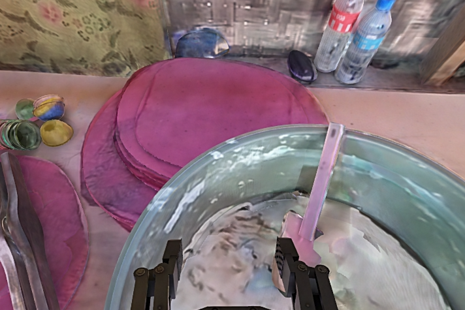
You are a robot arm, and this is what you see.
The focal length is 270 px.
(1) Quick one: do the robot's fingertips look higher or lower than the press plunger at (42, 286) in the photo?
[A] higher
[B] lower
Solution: [A] higher
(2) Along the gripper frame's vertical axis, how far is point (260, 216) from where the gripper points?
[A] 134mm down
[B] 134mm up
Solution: [A] 134mm down
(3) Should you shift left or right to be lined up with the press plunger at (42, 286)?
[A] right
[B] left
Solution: [B] left
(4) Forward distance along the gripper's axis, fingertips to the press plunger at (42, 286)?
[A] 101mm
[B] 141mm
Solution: [B] 141mm
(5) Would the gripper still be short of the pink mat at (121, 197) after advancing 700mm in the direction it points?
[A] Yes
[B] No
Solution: [B] No
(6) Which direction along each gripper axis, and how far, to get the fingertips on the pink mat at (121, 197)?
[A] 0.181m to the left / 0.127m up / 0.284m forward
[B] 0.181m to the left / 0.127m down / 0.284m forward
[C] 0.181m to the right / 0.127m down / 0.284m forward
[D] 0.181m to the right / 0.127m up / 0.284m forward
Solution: [B] 0.181m to the left / 0.127m down / 0.284m forward
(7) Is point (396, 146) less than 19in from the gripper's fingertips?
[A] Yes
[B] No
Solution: [A] Yes
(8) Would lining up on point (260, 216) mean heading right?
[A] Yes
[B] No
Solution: [A] Yes
